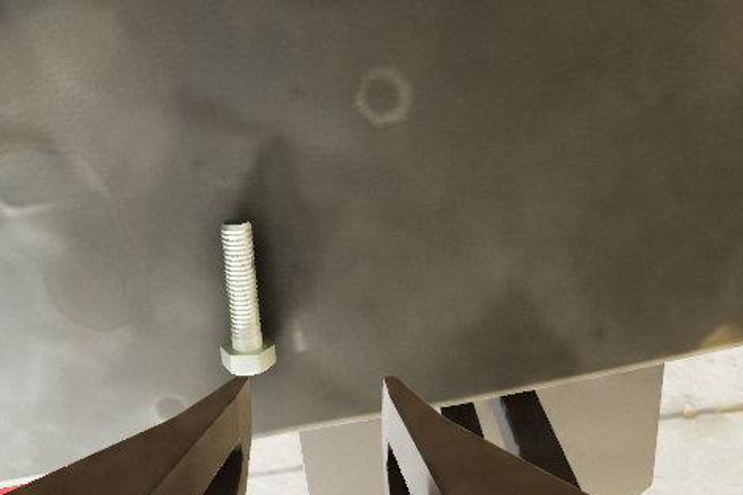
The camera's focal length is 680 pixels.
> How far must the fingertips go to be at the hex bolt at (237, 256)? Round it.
That's about 0.05 meters.
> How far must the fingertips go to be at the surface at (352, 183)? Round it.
That's about 0.07 meters.
